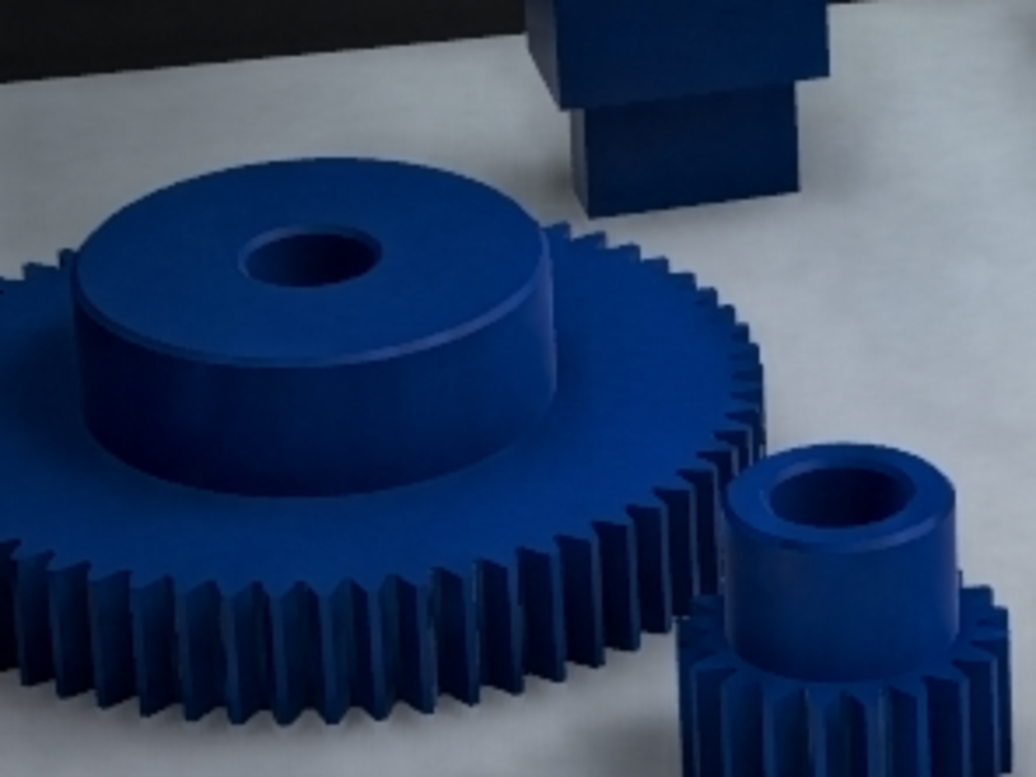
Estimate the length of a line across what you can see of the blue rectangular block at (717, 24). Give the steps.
Physical size ~ 2.4 cm
Endpoints: (525, 34), (828, 19)
Apparent size = sqrt((828 - 525)**2 + (34 - 19)**2) = 303 px
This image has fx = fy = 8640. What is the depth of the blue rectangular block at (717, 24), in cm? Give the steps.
Depth = focal length * physical size / apparent size = 8640 * 2.4 / 303 = 68.4 cm
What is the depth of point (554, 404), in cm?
60.8
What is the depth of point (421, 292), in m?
0.60
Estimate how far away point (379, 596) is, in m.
0.58
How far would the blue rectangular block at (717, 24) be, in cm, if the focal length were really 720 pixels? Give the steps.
Depth = focal length * physical size / apparent size = 720 * 2.4 / 303 = 5.7 cm
